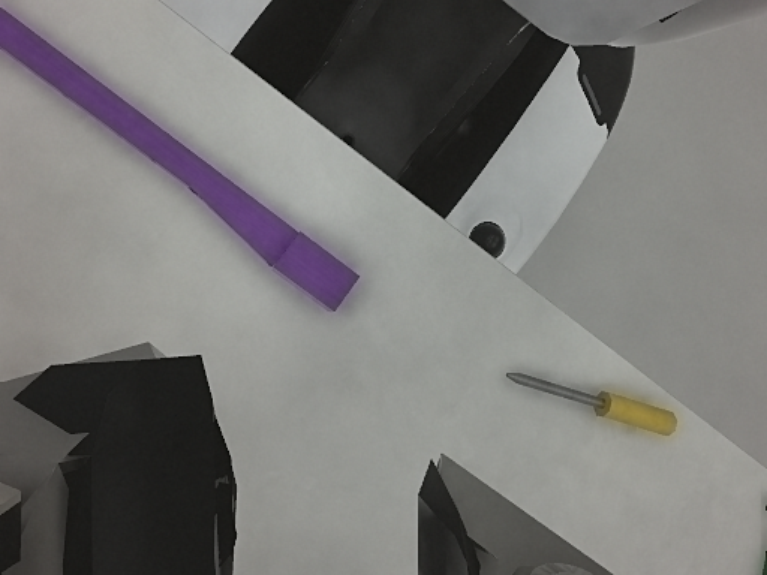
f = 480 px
in-plane offset from the gripper axis to point (393, 330) ... 14 mm to the right; 6 mm up
shift to point the gripper at the purple bar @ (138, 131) ... 95 mm to the left; 95 mm up
finger alignment to point (185, 294) ... 79 mm to the left; 26 mm up
three-part gripper move to point (164, 319) ... 87 mm to the left; 15 mm up; 128 mm forward
